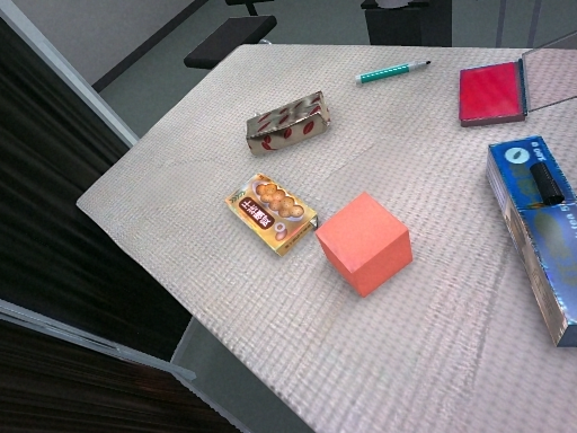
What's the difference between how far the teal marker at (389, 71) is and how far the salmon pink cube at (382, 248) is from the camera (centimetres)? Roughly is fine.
25 cm
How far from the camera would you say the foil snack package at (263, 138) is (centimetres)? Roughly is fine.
57 cm
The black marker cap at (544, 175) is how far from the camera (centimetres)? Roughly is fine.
31 cm
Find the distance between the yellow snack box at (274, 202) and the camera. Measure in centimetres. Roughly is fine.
48 cm
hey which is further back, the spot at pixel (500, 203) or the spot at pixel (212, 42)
The spot at pixel (212, 42)
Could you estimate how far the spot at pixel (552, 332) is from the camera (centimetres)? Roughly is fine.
28 cm
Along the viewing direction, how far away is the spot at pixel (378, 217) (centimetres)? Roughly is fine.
35 cm
